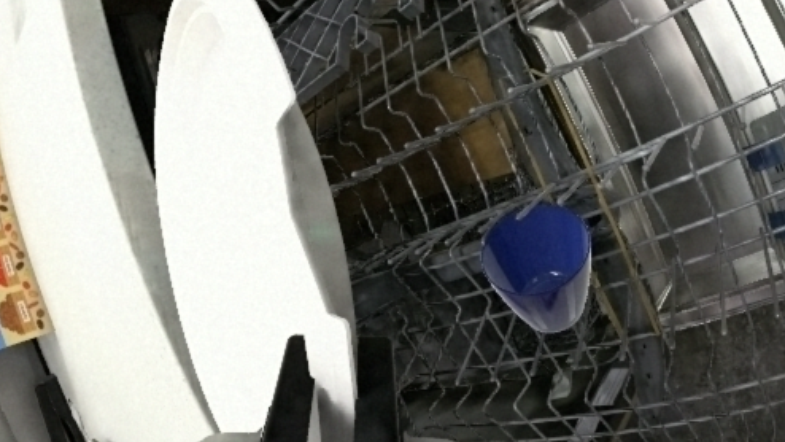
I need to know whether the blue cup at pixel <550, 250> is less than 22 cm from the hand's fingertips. no
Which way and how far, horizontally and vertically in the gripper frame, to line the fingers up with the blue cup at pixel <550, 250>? right: 14.3 cm / down: 10.5 cm
